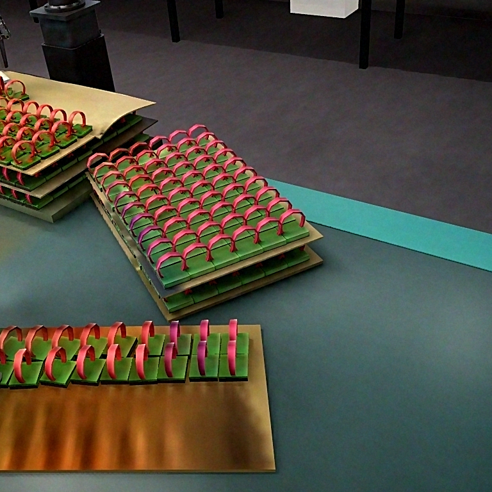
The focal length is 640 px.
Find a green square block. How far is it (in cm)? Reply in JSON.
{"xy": [83, 130], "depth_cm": 135.1}
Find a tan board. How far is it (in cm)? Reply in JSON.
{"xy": [262, 282], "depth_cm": 109.0}
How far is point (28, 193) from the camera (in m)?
1.279
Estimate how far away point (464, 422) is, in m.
0.837
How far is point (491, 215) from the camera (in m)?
2.471
